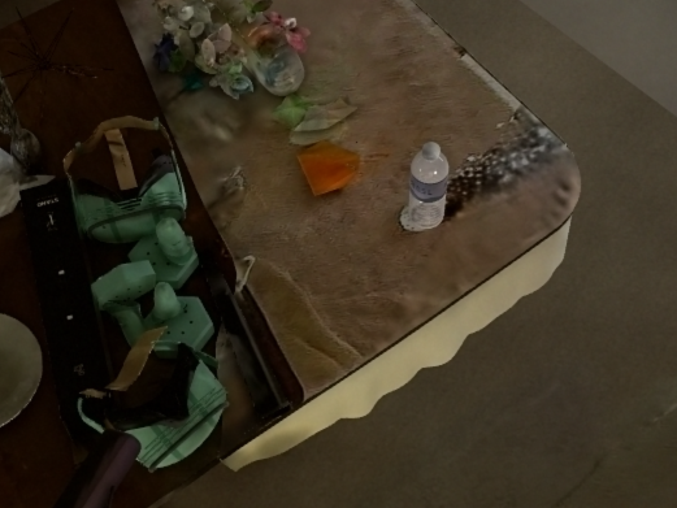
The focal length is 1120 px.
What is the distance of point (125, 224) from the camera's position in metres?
1.855

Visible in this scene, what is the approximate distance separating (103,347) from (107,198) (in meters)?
0.266

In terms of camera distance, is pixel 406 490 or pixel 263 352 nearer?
pixel 263 352

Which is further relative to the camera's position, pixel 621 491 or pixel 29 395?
pixel 621 491

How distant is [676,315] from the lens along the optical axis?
2.725m

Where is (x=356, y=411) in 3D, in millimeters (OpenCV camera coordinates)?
(31, 271, 1931)

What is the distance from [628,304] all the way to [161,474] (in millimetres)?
1441

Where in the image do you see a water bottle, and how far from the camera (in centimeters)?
[426, 187], 182.3 centimeters

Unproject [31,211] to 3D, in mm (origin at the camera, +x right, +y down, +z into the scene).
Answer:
(-518, -72, 1893)

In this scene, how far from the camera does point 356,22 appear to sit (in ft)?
7.187

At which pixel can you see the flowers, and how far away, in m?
(207, 38), 2.021 m

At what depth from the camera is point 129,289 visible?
1806mm

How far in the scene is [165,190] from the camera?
6.169 ft

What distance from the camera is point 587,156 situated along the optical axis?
9.799ft

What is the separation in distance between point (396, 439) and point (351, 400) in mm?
708

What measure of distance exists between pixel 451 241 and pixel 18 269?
741mm

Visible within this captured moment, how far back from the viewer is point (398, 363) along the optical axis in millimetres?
1920

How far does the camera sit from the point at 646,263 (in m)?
2.806

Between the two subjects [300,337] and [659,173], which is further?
[659,173]
